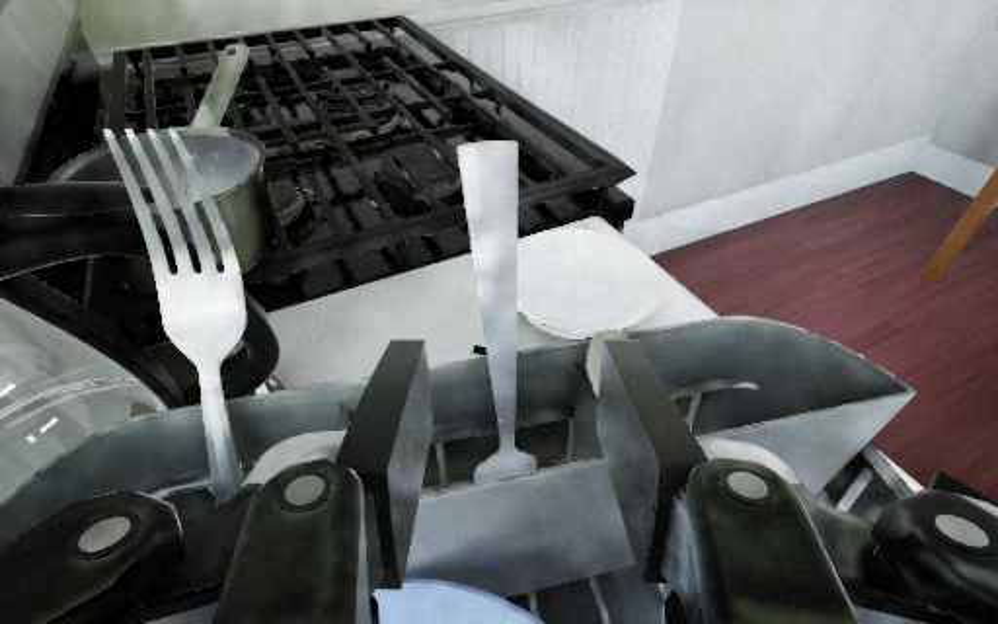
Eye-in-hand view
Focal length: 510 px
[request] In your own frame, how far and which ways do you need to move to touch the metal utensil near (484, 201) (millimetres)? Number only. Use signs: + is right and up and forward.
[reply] -8, 21, 77
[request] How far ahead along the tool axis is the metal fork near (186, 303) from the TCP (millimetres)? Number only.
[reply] 67
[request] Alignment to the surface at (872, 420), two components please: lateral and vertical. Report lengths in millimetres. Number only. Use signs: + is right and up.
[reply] 133, -55
